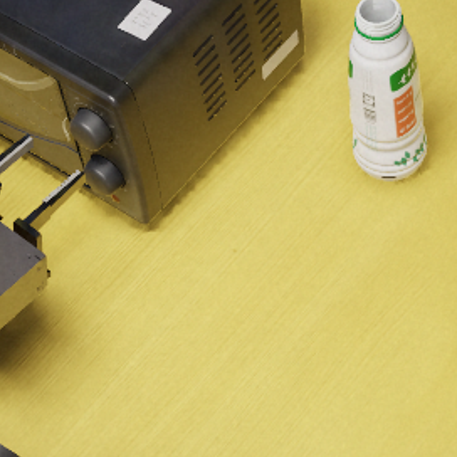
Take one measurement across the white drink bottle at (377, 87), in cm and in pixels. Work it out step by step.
True size ~ 5.9 cm
Endpoints: (349, 90), (419, 84)
Apparent size = sqrt((419 - 349)**2 + (90 - 84)**2) = 70 px
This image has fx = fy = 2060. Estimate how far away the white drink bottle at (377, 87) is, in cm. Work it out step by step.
Depth = focal length * true size / apparent size = 2060 * 5.9 / 70 = 173.6 cm
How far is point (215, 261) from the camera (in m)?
1.80
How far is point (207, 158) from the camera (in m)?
1.83
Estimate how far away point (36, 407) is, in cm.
173.5
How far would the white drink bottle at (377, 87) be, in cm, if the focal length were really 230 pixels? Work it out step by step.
Depth = focal length * true size / apparent size = 230 * 5.9 / 70 = 19.4 cm
